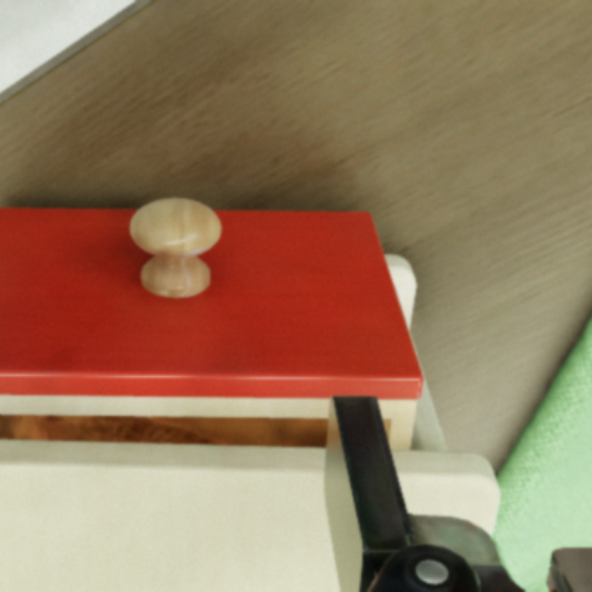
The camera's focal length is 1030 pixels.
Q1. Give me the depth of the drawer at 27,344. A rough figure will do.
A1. About 24 cm from the camera.

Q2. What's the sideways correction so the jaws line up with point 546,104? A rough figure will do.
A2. 11 cm to the right.

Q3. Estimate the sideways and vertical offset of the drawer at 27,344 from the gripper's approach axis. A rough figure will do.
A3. Shift 3 cm to the left and 2 cm down.

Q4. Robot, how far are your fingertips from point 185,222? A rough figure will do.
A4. Approximately 8 cm.

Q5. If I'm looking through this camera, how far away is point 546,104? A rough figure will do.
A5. 30 cm or so.

